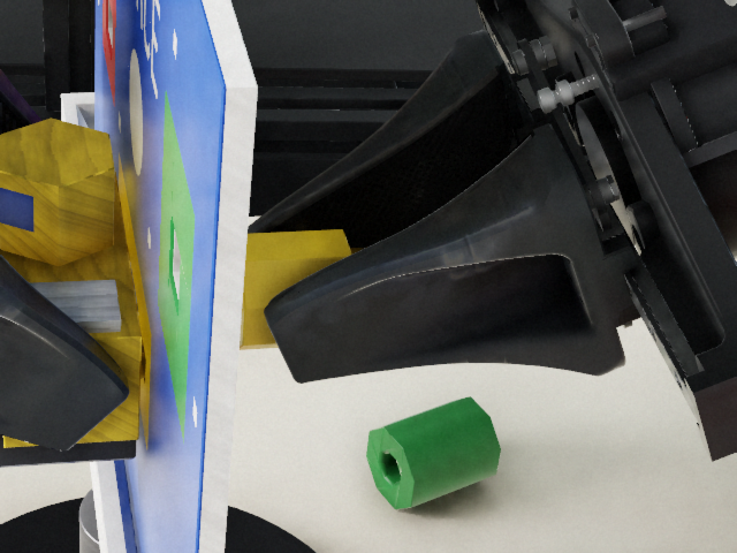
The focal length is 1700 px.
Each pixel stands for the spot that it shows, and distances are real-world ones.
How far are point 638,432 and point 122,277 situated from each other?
26.2 cm

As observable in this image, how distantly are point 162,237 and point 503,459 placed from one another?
26.6 cm

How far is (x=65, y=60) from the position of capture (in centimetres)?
71.7

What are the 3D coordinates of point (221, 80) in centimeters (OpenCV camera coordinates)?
(-2.0, -2.7, 23.4)

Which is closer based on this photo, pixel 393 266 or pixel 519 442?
pixel 393 266

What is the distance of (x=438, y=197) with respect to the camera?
0.395m

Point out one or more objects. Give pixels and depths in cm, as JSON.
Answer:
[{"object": "green cylinder", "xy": [407, 479], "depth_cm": 51.9}]

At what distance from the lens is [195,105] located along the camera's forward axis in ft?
0.854

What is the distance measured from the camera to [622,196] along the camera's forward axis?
36.8cm

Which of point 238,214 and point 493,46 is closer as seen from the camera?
point 238,214

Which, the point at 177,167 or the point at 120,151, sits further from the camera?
the point at 120,151

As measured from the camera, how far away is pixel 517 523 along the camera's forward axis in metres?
0.532

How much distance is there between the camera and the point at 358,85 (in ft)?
3.868

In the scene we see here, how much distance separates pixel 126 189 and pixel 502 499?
0.208 m

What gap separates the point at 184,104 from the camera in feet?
0.893

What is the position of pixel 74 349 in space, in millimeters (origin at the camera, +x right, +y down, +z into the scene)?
(-57, 14, 332)

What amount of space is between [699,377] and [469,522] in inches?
8.80

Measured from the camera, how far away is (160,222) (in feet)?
1.031
